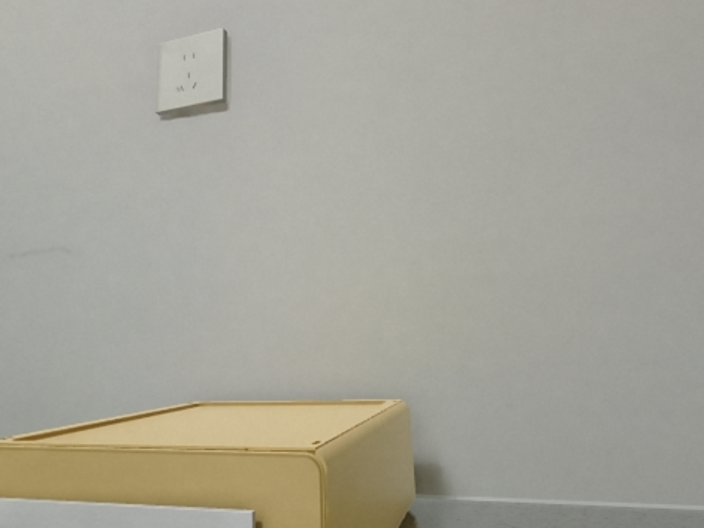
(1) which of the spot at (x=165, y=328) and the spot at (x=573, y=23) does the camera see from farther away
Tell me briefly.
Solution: It's the spot at (x=165, y=328).
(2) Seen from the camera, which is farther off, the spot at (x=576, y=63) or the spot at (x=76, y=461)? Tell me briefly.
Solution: The spot at (x=576, y=63), it's more distant.
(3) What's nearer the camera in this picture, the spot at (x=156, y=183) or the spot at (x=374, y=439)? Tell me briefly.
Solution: The closer one is the spot at (x=374, y=439).
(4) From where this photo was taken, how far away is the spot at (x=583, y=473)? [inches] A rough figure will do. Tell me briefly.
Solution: It's about 16 inches away.
